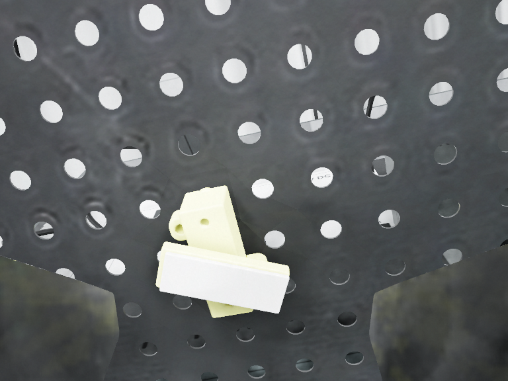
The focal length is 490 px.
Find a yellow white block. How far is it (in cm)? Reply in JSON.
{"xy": [249, 279], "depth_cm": 12.2}
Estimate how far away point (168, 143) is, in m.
0.127
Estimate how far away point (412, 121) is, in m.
0.123
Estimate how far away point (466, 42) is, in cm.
11.5
